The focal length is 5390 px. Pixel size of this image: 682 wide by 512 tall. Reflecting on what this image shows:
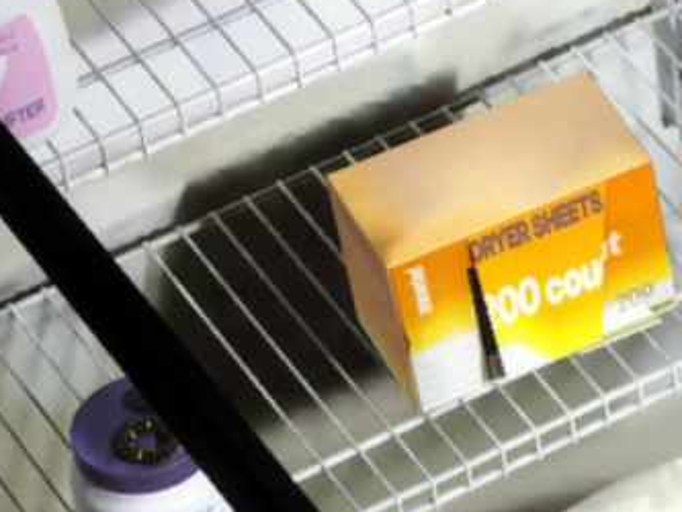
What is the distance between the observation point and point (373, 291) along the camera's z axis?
11.115ft

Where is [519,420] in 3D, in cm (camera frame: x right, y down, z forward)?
(12.9, 12.0, 390.7)

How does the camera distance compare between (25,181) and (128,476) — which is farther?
(128,476)

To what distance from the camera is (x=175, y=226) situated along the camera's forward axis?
11.842 ft

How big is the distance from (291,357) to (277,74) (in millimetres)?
255

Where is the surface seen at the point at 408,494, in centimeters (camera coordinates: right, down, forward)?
(4.2, 14.9, 336.9)

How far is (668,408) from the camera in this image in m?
3.99

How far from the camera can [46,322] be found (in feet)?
11.81

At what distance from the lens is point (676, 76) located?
3736 mm

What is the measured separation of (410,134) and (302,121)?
95mm

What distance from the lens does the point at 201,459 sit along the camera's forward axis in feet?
4.76

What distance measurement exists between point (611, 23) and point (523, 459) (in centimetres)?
42.7

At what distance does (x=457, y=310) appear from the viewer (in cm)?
336.3

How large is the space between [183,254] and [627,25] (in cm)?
34.1

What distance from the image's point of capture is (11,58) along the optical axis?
3011 mm
